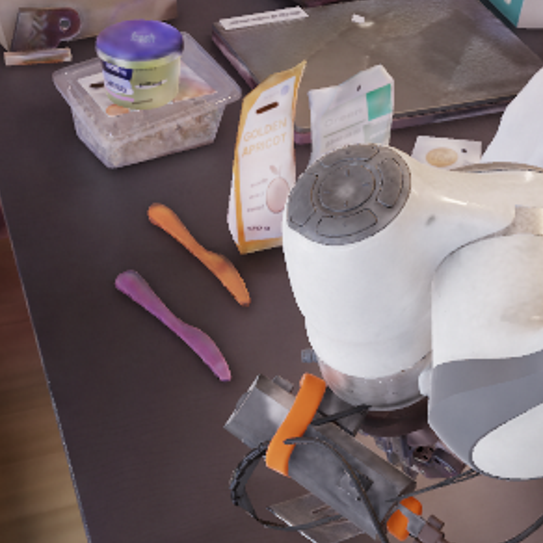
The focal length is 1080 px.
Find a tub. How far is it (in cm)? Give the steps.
Pixel: (155, 38)
Endpoints: (94, 43), (183, 43)
Apparent span = 183 - 94 = 89 px
Actual span: about 9.2 cm
Depth = focal length * actual span / apparent span = 1080 * 9.2 / 89 = 111.6 cm
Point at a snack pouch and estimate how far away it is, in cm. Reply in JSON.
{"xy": [268, 119], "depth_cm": 99.4}
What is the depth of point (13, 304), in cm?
209.6
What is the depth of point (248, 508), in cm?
70.6
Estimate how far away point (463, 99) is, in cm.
133.4
